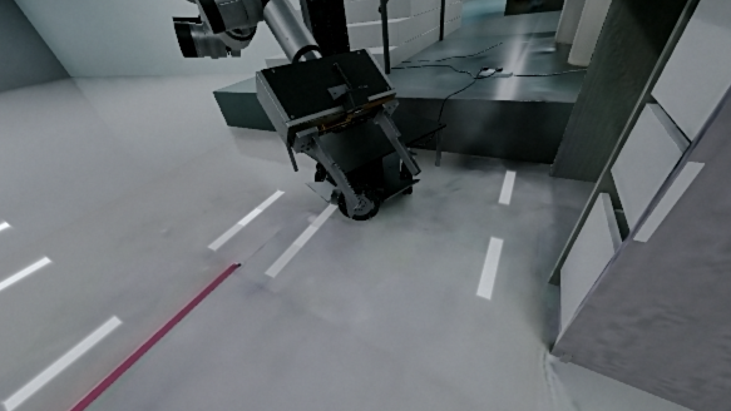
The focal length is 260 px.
delta depth the surface at x=187, y=193 vs the surface at x=31, y=315 (millimetres)? Approximately 546 millimeters
delta depth the surface at x=212, y=189 vs the surface at x=547, y=204 (millimetres)? Approximately 416 millimeters
delta depth the surface at x=507, y=158 vs the surface at x=482, y=217 (millimetres)? Approximately 311 millimeters
Please report the distance between the lens and the white desk drawer at x=681, y=93. Answer in millimetres. Approximately 360 millimeters
Would the surface at x=321, y=405 be more than 1000 millimeters from the camera in this shot? No
